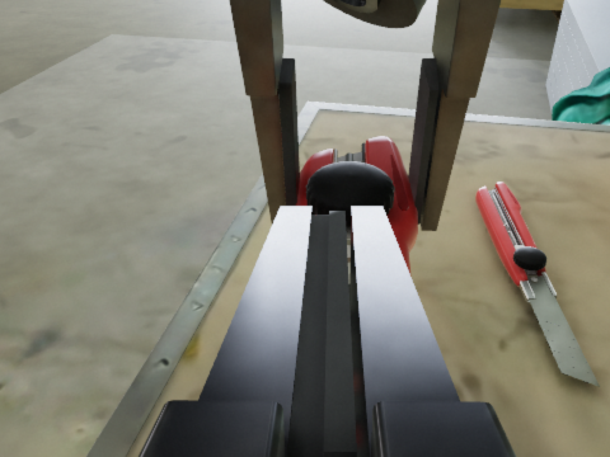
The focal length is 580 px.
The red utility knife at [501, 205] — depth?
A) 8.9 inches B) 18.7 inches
B
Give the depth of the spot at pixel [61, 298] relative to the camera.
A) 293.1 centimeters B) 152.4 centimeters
B
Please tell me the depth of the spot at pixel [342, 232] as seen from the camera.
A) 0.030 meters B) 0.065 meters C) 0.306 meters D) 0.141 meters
B
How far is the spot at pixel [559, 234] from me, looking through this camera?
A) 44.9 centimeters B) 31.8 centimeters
A
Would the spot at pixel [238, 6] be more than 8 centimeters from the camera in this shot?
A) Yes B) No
A
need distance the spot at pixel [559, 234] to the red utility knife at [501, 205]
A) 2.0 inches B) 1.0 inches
A
